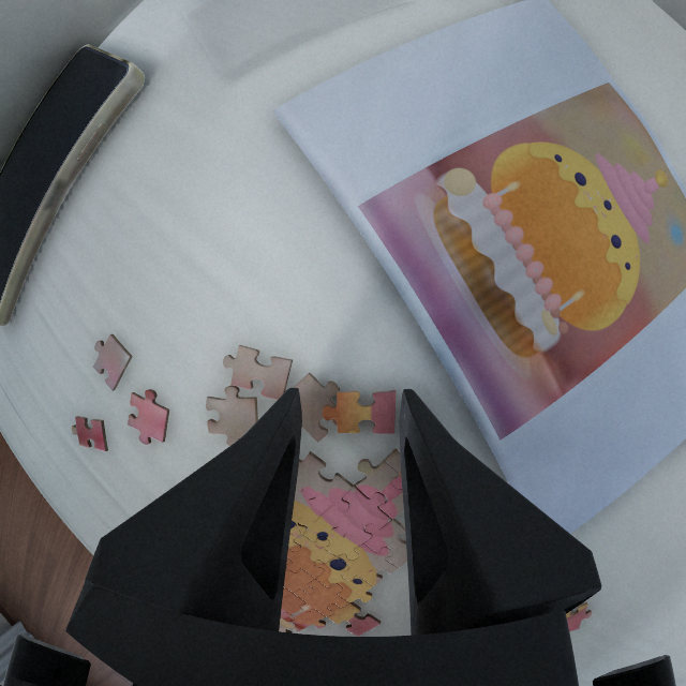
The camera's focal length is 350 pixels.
Counting only the direction the gripper points, the black smartphone @ (53, 125) is ahead of the jaw tips by 0.082 meters.
In the gripper's forward direction, the gap from the tips to the surface at (671, 292) measures 0.021 meters.
The forward distance from the fingertips along the gripper's pointing direction to the surface at (558, 219) is 0.037 meters.
The black smartphone @ (53, 125) is positioned to the gripper's left.
In the gripper's forward direction, the gap from the tips to the surface at (83, 249) measures 0.052 meters.
